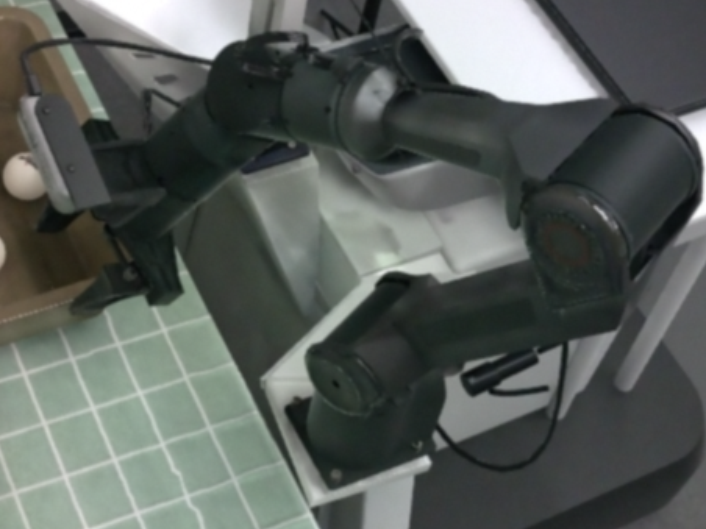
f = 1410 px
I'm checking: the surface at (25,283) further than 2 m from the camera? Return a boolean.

False

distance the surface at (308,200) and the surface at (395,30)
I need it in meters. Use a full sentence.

distance from the surface at (308,200) to the surface at (395,30) is roughly 0.21 m

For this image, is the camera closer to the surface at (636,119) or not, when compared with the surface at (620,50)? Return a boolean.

True

